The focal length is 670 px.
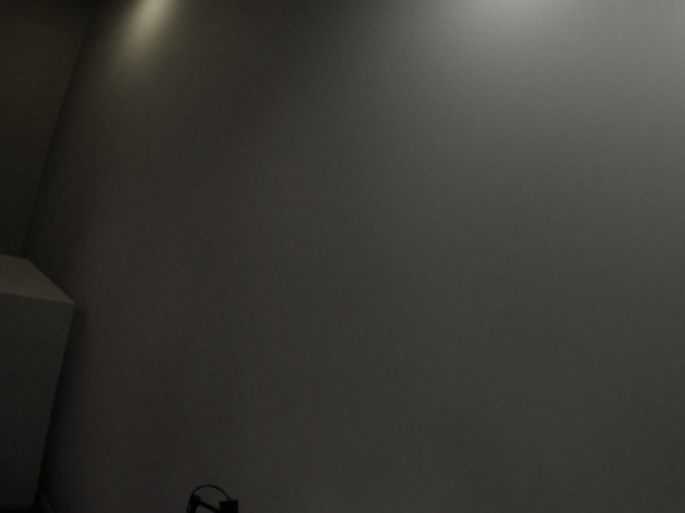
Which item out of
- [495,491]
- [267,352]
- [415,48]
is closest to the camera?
[495,491]

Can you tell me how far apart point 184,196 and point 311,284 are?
0.793m

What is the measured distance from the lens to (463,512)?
1293 millimetres

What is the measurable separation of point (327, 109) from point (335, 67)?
0.426ft

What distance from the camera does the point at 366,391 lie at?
154.9 centimetres

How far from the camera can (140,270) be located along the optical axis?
2.460m

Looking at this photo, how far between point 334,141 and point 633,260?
90.8 centimetres

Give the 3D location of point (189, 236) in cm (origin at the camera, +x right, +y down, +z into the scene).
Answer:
(-51.8, -6.9, 224.3)

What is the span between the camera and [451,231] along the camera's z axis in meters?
1.464

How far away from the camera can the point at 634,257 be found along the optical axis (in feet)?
3.770

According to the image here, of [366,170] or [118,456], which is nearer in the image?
[366,170]

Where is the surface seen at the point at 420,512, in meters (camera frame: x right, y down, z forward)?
(0.172, 0.547, 1.367)

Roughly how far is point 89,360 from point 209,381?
3.069 feet

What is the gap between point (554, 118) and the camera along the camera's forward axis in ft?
4.348

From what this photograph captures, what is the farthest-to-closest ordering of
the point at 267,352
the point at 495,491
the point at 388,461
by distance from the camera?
1. the point at 267,352
2. the point at 388,461
3. the point at 495,491

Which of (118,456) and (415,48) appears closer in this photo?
(415,48)

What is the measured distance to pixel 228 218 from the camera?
2092mm

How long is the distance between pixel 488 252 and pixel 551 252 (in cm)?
14.9

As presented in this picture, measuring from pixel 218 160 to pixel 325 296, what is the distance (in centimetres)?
74.7

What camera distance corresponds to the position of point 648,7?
1.204 meters

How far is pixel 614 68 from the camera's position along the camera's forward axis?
4.075 ft

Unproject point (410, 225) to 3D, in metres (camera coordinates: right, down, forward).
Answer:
(0.157, -0.073, 1.552)
